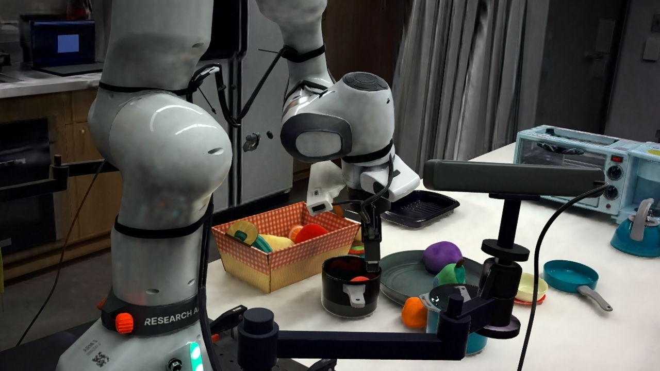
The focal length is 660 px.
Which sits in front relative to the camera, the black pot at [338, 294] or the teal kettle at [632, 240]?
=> the black pot
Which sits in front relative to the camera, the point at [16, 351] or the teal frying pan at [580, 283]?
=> the point at [16, 351]
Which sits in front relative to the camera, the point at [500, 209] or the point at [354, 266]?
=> the point at [354, 266]
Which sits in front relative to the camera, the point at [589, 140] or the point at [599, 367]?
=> the point at [599, 367]
